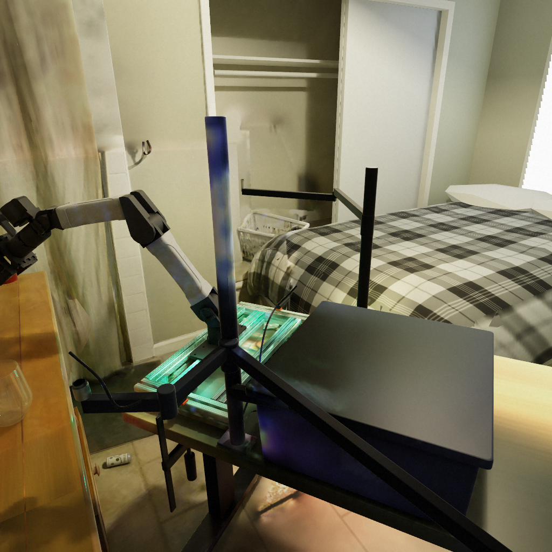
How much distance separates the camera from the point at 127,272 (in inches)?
88.39

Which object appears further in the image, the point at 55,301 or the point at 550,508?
the point at 55,301

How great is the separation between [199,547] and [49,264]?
1420mm

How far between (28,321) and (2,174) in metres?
0.917

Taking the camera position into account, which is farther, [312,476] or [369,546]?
[369,546]

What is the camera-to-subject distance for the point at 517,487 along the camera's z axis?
2.435 feet

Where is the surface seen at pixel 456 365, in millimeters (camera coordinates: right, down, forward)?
(348, 172, 787)

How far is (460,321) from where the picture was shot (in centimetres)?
157.8

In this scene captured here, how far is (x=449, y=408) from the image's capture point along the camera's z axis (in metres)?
0.674

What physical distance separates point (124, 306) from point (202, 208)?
0.713 m

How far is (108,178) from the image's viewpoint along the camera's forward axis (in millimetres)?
2037

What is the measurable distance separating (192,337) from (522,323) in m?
1.817

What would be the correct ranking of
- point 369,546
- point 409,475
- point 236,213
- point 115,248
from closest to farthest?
point 409,475 < point 369,546 < point 115,248 < point 236,213

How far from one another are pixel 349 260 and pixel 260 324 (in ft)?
2.911

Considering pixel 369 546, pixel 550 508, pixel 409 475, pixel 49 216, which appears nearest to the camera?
pixel 409 475

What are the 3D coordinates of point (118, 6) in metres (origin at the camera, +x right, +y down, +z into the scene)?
(-0.708, -1.213, 1.839)

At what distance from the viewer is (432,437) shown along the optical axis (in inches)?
24.21

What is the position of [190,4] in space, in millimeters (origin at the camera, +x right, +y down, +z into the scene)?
(-415, -1321, 1983)

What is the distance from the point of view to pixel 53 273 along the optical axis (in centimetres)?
199.1

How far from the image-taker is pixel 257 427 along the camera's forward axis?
89.4 centimetres

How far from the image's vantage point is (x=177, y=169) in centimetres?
221.5

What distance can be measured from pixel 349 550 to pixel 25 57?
222.4 cm

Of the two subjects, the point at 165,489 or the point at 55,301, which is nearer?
the point at 165,489
